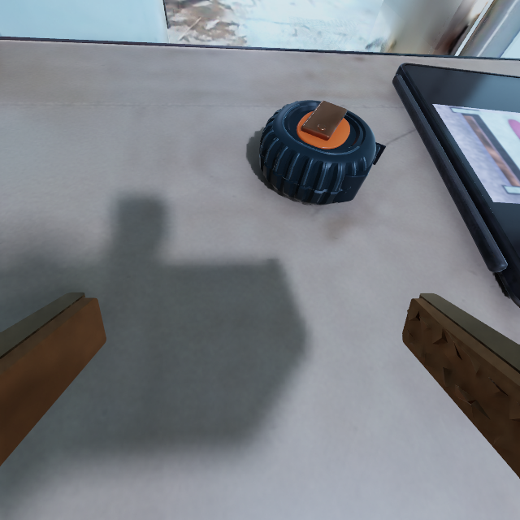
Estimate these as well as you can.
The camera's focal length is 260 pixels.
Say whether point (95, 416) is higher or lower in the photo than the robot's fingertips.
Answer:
lower
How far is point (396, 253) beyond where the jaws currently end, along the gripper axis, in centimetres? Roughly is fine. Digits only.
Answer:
10
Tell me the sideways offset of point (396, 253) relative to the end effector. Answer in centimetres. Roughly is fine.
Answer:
9 to the right
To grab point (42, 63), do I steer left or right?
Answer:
left
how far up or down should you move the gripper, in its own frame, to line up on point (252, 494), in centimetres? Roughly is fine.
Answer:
8 down
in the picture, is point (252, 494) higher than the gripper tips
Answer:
no
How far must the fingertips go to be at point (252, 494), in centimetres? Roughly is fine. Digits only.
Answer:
8
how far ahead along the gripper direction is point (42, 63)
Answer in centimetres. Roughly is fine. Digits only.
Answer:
22
